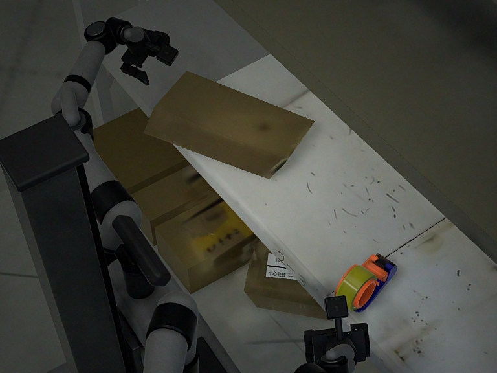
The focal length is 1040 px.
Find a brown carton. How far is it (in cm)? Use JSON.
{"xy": [241, 126], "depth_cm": 262.4}
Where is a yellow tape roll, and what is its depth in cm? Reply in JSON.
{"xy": [362, 274], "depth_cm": 228.4}
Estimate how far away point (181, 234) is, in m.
2.94
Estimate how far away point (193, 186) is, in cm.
304.1
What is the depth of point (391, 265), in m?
2.35
